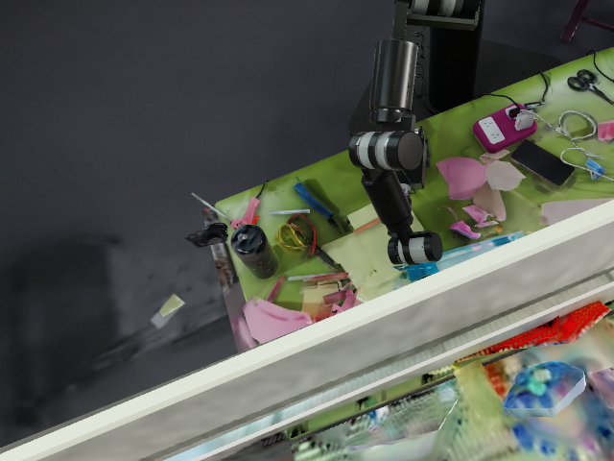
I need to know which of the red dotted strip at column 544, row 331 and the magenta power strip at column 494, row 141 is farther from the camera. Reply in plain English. The magenta power strip is further away.
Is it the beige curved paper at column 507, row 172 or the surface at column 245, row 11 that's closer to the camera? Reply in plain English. The beige curved paper at column 507, row 172 is closer.
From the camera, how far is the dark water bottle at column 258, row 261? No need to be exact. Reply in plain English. That's 5ft.
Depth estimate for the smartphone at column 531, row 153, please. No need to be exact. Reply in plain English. The camera is 5ft from the smartphone at column 531, row 153.
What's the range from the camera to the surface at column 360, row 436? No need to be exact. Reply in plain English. 4ft.
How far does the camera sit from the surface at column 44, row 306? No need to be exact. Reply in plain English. It's roughly 8ft from the lens.
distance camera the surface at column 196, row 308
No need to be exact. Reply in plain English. Close to 8ft.
